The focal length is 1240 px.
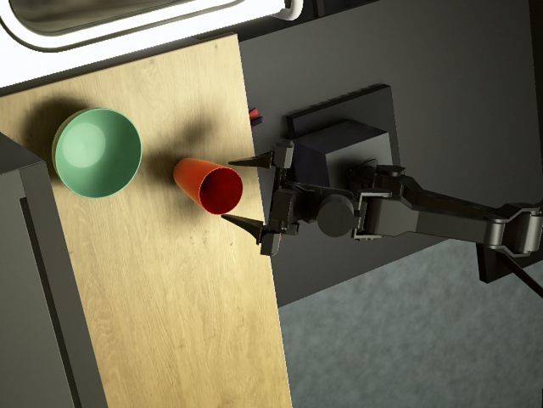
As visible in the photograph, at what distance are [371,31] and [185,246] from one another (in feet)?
1.957

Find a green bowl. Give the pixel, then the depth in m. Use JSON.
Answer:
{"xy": [83, 156], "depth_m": 2.006}

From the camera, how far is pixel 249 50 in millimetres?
2288

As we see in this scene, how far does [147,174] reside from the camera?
207.7 cm

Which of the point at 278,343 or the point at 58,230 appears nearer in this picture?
the point at 58,230

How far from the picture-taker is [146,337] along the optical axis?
2.157 metres

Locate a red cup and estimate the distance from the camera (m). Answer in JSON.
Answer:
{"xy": [221, 178], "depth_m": 2.075}

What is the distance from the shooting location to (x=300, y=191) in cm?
198.0

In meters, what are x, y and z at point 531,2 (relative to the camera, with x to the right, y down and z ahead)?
(0.549, -0.423, 2.607)

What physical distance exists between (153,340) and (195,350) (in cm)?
8.8

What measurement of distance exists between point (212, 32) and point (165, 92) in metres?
1.063

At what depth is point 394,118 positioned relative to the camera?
8.064ft

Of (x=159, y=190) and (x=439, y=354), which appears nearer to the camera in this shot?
(x=159, y=190)

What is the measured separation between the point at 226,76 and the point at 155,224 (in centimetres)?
28.1

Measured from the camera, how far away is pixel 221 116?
6.949 feet

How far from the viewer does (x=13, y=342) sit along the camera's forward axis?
683mm

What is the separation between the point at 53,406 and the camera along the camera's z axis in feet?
2.312

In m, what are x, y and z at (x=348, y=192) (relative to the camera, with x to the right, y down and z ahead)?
(0.125, -0.019, 2.004)

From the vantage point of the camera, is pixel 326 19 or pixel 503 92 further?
pixel 503 92
